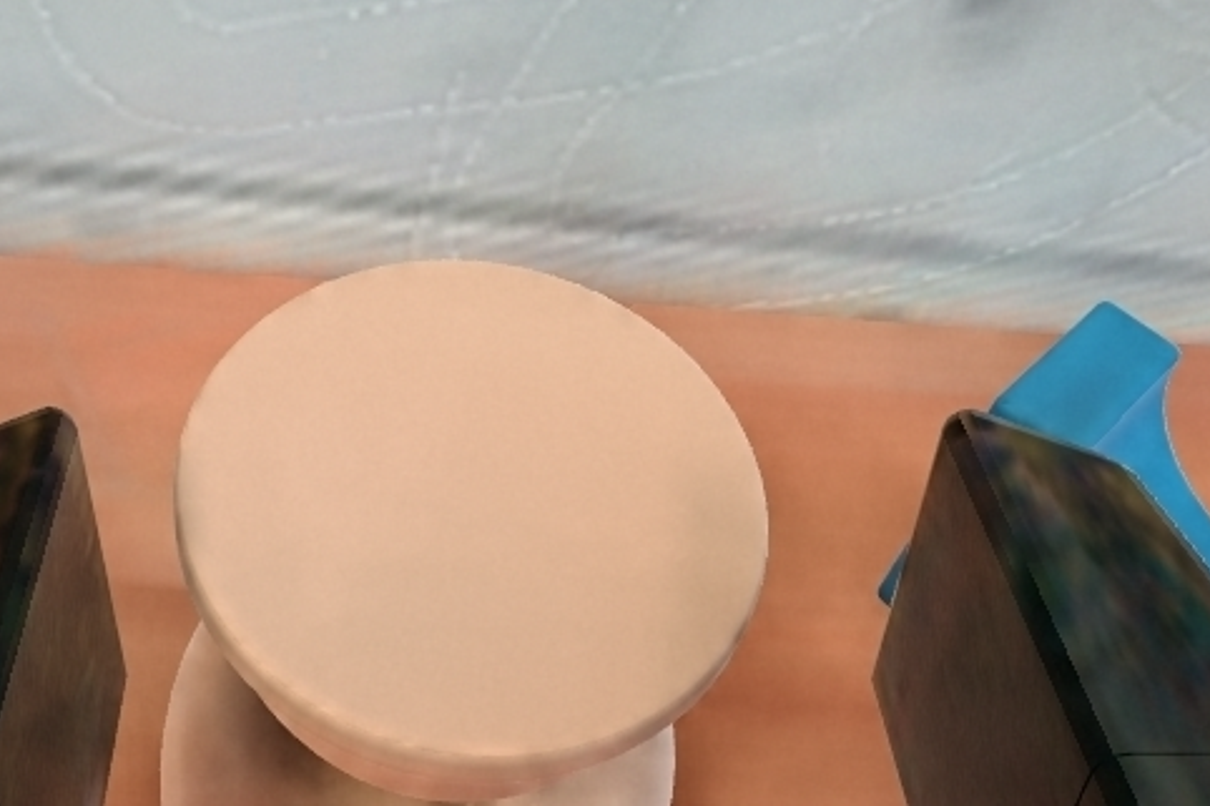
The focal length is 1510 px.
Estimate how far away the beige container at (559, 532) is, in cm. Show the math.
Physical size: about 4.0 cm
Opposite edges: (175, 532), (767, 532)
Size in pixels = 767 - 175 = 592 px
Depth = focal length * physical size / size in pixels = 1510 * 4.0 / 592 = 10.2 cm
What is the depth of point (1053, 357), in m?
0.140
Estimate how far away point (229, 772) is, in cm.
11.8
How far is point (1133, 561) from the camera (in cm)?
7.8
